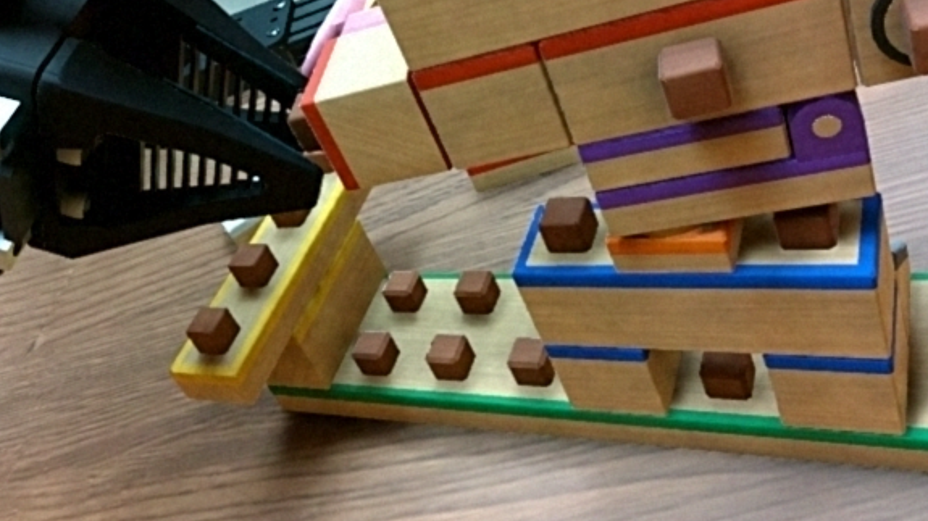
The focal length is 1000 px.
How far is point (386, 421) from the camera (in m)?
0.382
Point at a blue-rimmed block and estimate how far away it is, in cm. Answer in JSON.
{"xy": [838, 300], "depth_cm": 25.1}
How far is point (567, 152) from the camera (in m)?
0.448
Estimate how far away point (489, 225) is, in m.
0.446
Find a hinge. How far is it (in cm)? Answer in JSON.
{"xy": [691, 179], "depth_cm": 24.7}
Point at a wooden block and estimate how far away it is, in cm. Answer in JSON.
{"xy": [342, 107], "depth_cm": 25.7}
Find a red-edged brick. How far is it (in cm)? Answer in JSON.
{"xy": [667, 81], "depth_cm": 21.8}
